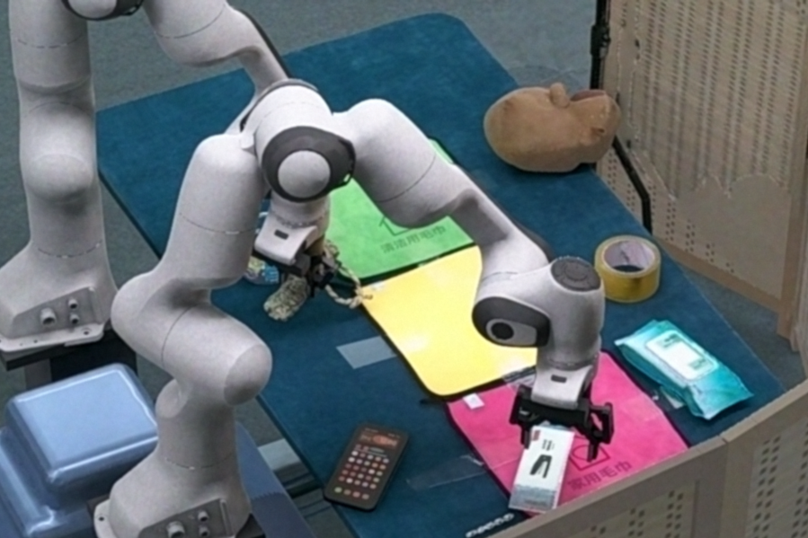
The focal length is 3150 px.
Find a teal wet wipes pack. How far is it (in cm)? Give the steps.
Pixel: (710, 389)
Edges: (668, 387), (701, 347)
Span in pixels = √((701 - 668)² + (387 - 347)²) = 52 px
Real span ≈ 8.0 cm
Distance = focal length · real span / span in pixels = 3150 · 8.0 / 52 = 484.6 cm
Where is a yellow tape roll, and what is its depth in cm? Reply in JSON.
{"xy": [640, 251], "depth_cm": 489.3}
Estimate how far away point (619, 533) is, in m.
3.272
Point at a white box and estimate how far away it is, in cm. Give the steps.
Pixel: (546, 470)
Edges: (519, 464), (563, 475)
Span in pixels = √((563 - 519)² + (475 - 464)²) = 45 px
Real span ≈ 6.6 cm
Distance = focal length · real span / span in pixels = 3150 · 6.6 / 45 = 462.0 cm
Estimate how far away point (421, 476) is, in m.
4.587
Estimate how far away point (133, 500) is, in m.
4.426
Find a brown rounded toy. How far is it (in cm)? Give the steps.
Pixel: (593, 117)
Edges: (484, 127), (619, 127)
Span in pixels = 619 - 484 = 135 px
Real span ≈ 21.7 cm
Distance = focal length · real span / span in pixels = 3150 · 21.7 / 135 = 506.3 cm
